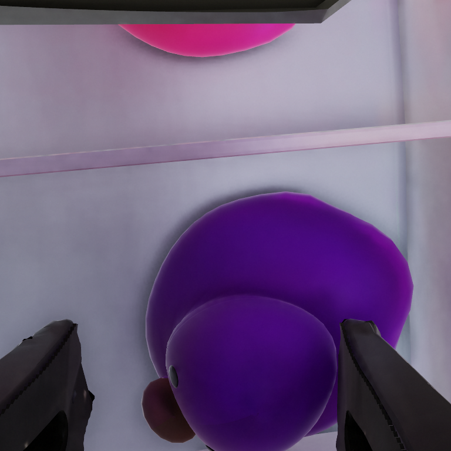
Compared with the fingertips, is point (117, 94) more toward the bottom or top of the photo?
Top.
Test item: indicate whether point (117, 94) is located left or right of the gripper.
Left.
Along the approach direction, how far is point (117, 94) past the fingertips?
Approx. 0.052 metres.
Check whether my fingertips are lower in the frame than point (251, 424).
No.
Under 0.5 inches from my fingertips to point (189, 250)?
No.
